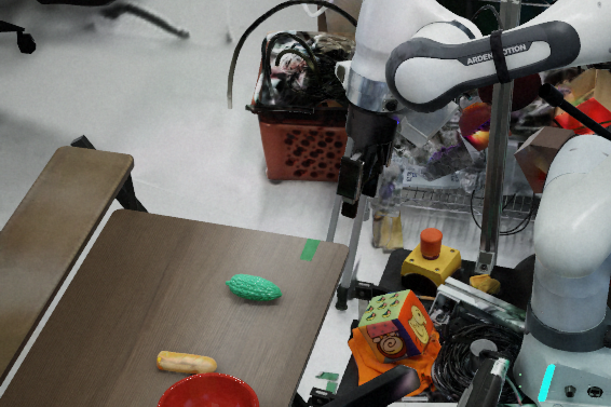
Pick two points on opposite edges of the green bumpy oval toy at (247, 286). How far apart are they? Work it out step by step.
Actual span ~ 10.0 cm
Endpoints: (225, 282), (281, 293)
Span in pixels = sqrt((281 - 225)**2 + (293 - 282)**2) = 57 px
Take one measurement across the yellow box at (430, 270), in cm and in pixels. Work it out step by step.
Actual span ~ 9.0 cm
Endpoints: (418, 291), (445, 246)
Span in pixels = sqrt((445 - 418)**2 + (291 - 246)**2) = 52 px
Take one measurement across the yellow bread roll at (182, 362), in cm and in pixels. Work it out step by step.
Actual span ~ 9.9 cm
Endpoints: (156, 359), (216, 367)
Span in pixels = sqrt((216 - 156)**2 + (367 - 359)**2) = 61 px
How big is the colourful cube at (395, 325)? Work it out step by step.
Actual span ~ 11.6 cm
Endpoints: (378, 295), (413, 356)
Span in pixels = sqrt((413 - 378)**2 + (356 - 295)**2) = 70 px
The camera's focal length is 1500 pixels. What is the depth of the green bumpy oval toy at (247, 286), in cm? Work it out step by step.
Depth = focal length * actual span / span in pixels = 1500 * 10.0 / 57 = 263.2 cm
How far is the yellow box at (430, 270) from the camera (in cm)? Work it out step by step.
Depth = focal length * actual span / span in pixels = 1500 * 9.0 / 52 = 259.6 cm
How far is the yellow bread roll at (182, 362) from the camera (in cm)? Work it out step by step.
Depth = focal length * actual span / span in pixels = 1500 * 9.9 / 61 = 243.4 cm
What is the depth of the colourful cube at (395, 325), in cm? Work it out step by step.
Depth = focal length * actual span / span in pixels = 1500 * 11.6 / 70 = 248.6 cm
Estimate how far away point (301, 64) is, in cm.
387.5
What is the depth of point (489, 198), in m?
2.51
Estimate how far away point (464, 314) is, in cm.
245.6
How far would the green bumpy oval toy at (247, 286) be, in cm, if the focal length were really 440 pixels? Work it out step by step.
Depth = focal length * actual span / span in pixels = 440 * 10.0 / 57 = 77.2 cm
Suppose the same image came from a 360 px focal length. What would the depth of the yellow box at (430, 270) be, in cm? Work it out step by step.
Depth = focal length * actual span / span in pixels = 360 * 9.0 / 52 = 62.3 cm
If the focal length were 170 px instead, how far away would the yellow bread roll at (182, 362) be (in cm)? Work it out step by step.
Depth = focal length * actual span / span in pixels = 170 * 9.9 / 61 = 27.6 cm
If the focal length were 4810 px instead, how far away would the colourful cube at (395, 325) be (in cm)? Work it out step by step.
Depth = focal length * actual span / span in pixels = 4810 * 11.6 / 70 = 797.1 cm
